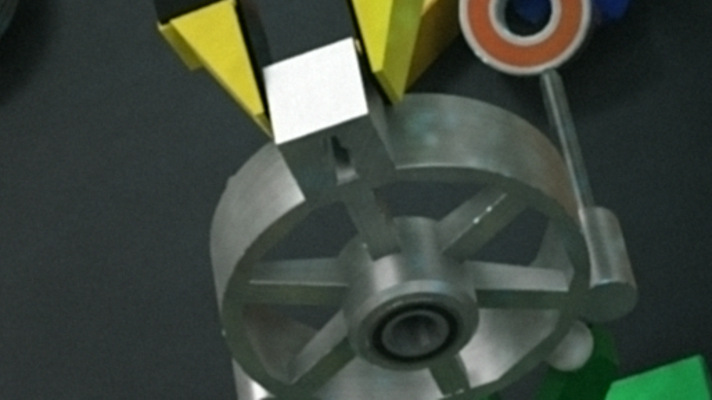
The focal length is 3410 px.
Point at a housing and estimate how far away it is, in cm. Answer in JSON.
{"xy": [416, 306], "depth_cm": 86.0}
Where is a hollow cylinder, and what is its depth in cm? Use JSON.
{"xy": [511, 57], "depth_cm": 114.0}
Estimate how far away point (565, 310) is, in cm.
89.0
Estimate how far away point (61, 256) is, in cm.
116.2
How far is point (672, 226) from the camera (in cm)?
109.9
